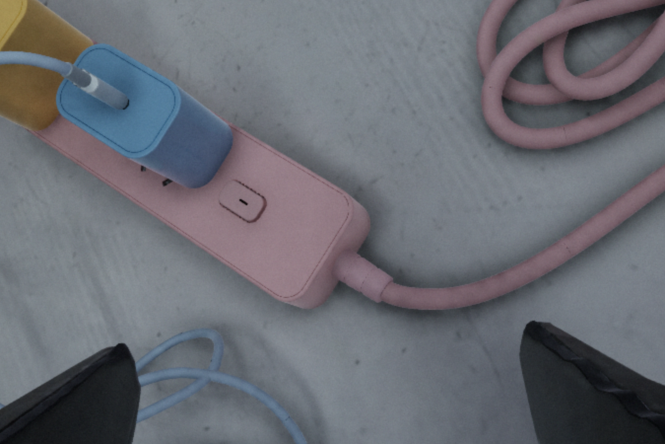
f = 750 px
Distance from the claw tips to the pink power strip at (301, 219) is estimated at 12 cm.
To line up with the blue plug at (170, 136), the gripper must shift left.
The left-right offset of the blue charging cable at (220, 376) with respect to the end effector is 4 cm to the left.
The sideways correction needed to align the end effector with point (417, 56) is 4 cm to the right.
